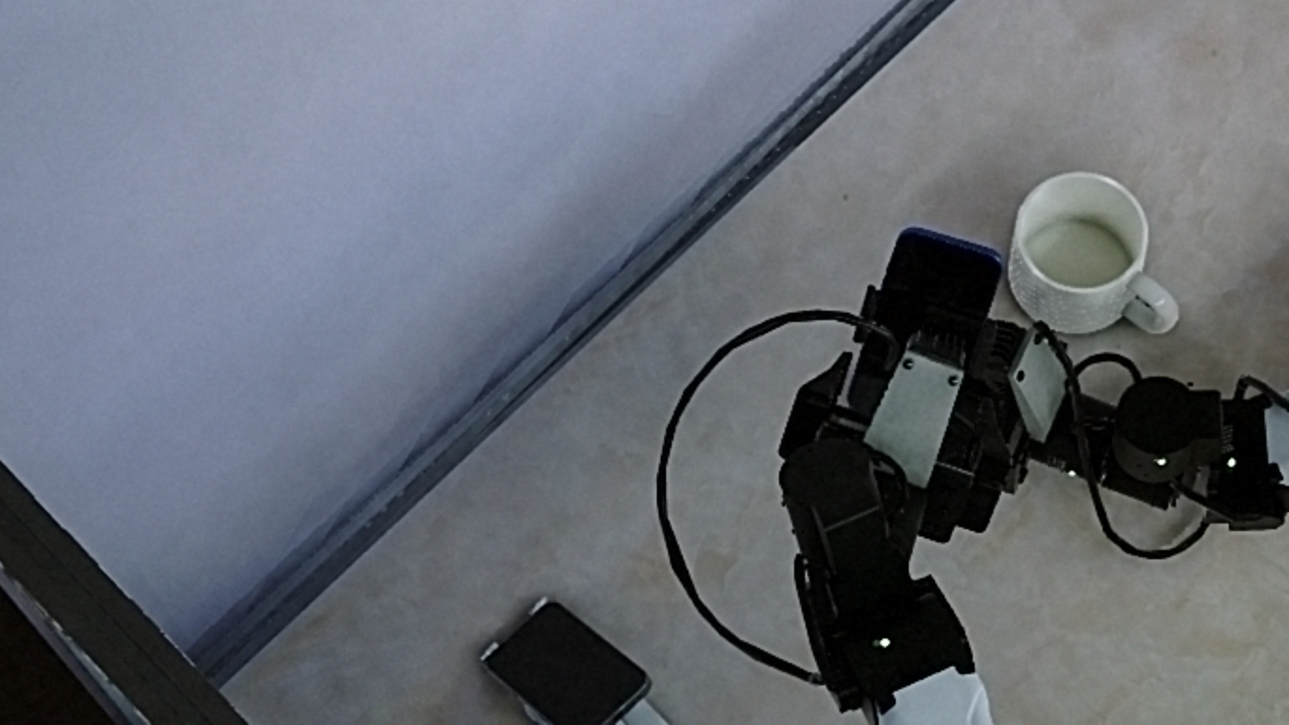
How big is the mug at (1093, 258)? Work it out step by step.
True size ≈ 12.1 cm
Edge pixels: (1093, 173), (1093, 331)
Apparent size = 331 - 173 = 158 px
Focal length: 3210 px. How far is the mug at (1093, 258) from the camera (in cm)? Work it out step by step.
Distance from the camera = focal length × true size / apparent size = 3210 × 12.1 / 158 = 245.8 cm
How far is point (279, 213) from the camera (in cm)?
195.2
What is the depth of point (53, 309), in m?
1.814
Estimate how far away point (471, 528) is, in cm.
237.5
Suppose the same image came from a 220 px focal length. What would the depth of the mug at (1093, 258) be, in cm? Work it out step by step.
Distance from the camera = focal length × true size / apparent size = 220 × 12.1 / 158 = 16.8 cm
